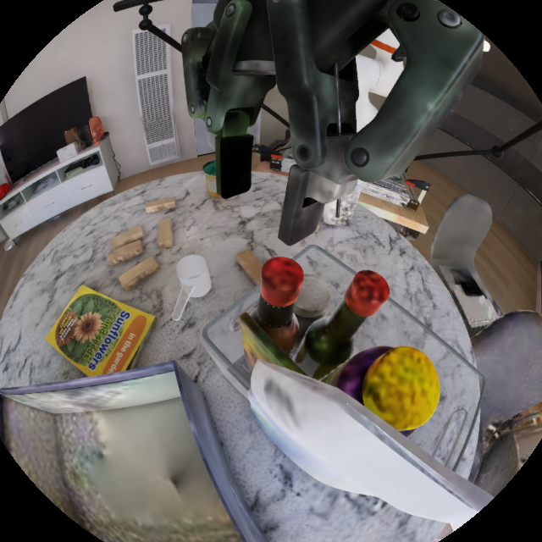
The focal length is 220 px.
The distance of the yellow book @ column 106, row 343 from the bottle @ column 327, row 338 is about 296 mm.
The photo places the yellow book @ column 106, row 343 at a depth of 241 mm.
Looking at the wooden block @ column 125, row 255 and the bottle @ column 327, row 338, the one further back is the wooden block.
Of the spot at column 220, row 423 and the white scoop @ column 191, row 282, the one in front from the camera's view is the spot at column 220, row 423.
The distance between the lens and the spot at column 347, row 190 is 72 mm.
Between the spot at column 143, row 453 and the spot at column 392, row 415, the one closer to the camera is the spot at column 392, row 415.
The range from the camera to the spot at column 251, row 186 is 540 mm.
In the depth comparison of the spot at column 286, row 305 and the spot at column 252, row 314, the closer one is the spot at column 286, row 305.
